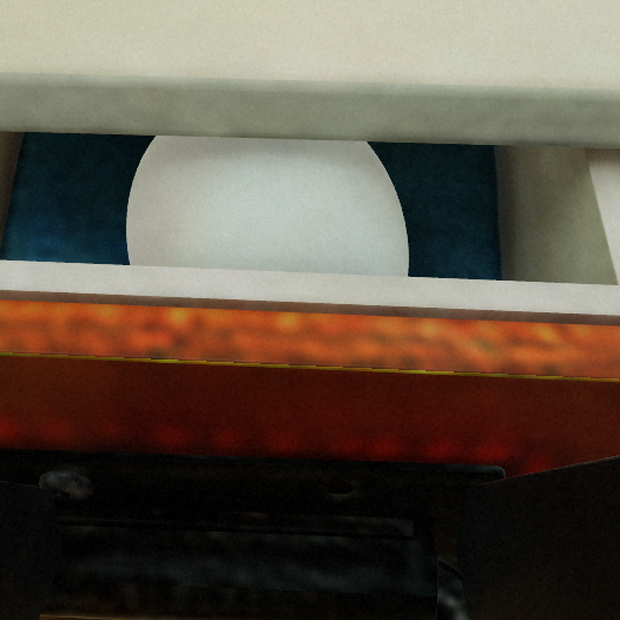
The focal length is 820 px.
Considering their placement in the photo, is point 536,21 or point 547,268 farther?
point 547,268

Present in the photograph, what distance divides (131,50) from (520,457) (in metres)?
0.07

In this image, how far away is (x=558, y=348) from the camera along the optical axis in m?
0.10

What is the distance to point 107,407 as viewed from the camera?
10.3cm

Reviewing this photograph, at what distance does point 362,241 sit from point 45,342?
0.148 ft

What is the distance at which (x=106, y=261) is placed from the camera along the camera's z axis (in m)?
0.16

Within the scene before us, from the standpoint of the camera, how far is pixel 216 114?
10.8 centimetres

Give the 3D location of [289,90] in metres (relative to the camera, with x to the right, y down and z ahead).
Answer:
(-0.003, -0.028, 0.104)

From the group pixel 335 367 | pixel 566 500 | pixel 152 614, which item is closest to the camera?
pixel 566 500

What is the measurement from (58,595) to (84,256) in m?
0.07

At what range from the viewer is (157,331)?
0.10m

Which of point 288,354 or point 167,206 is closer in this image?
point 288,354

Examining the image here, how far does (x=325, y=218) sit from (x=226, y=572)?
5.2 centimetres

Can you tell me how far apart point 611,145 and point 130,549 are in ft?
0.28

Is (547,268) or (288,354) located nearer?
(288,354)

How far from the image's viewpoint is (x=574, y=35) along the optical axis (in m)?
0.11

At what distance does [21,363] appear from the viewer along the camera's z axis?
0.10 metres

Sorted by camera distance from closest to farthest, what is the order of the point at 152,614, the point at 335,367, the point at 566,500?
the point at 566,500 < the point at 335,367 < the point at 152,614

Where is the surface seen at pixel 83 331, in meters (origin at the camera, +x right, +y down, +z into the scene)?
(-0.027, 0.003, 0.097)

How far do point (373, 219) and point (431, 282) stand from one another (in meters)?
0.02

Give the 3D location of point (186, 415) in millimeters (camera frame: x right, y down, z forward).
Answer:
(-16, 13, 104)

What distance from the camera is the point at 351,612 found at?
0.12m

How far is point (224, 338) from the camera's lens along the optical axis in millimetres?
97
